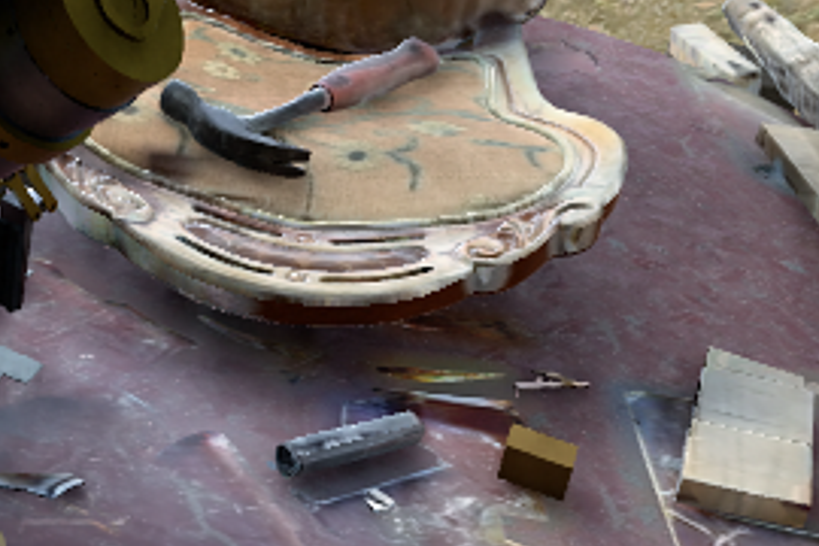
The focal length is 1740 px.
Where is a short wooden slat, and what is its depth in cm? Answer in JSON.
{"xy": [747, 401], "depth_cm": 135.9}
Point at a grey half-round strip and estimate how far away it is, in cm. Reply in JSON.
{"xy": [289, 465], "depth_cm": 118.4}
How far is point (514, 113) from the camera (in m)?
1.552
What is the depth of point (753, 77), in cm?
205.1
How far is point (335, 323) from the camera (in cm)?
127.4
